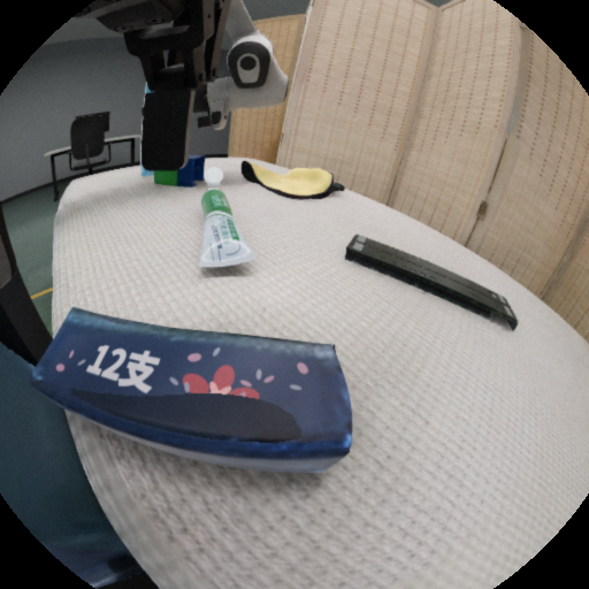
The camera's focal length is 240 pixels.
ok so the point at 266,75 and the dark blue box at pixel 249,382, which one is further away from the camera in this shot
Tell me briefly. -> The point at 266,75 is more distant.
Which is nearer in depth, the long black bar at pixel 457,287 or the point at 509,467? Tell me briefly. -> That would be the point at 509,467.
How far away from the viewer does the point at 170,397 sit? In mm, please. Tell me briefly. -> Roughly 87 mm.
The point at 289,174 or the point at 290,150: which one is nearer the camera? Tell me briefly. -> The point at 289,174 sits closer.
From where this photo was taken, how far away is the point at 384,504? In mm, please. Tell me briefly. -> Depth: 87 mm.
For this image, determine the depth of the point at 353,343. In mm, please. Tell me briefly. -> 185 mm or so.
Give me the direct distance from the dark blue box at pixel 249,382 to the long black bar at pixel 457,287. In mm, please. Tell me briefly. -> Around 291 mm.
